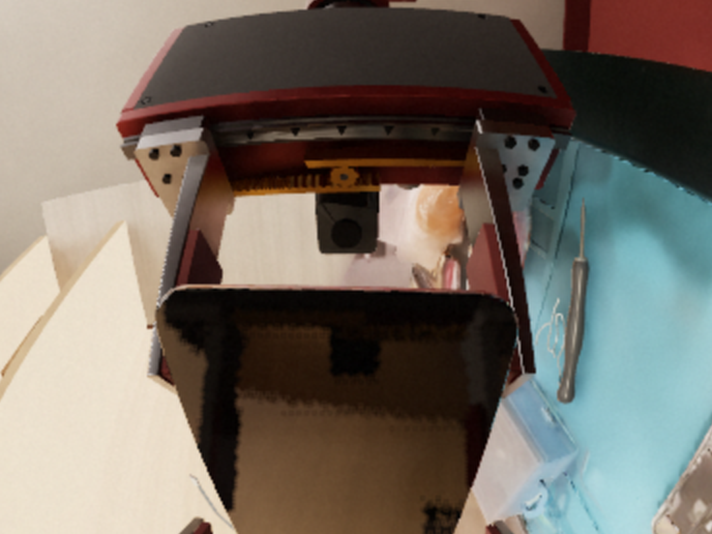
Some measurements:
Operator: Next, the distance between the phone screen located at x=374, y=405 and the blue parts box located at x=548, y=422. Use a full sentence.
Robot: As the crow flies, the phone screen located at x=374, y=405 to the blue parts box located at x=548, y=422 is 24.7 centimeters.
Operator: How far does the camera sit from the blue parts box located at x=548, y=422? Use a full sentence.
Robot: The blue parts box located at x=548, y=422 lies at roughly 27.2 centimeters from the camera.
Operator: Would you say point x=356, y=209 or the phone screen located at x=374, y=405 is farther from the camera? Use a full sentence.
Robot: For point x=356, y=209 versus the phone screen located at x=374, y=405, the deeper object is point x=356, y=209.
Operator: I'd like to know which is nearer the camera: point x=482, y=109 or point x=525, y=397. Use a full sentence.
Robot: Of point x=482, y=109 and point x=525, y=397, the shallower in depth is point x=482, y=109.
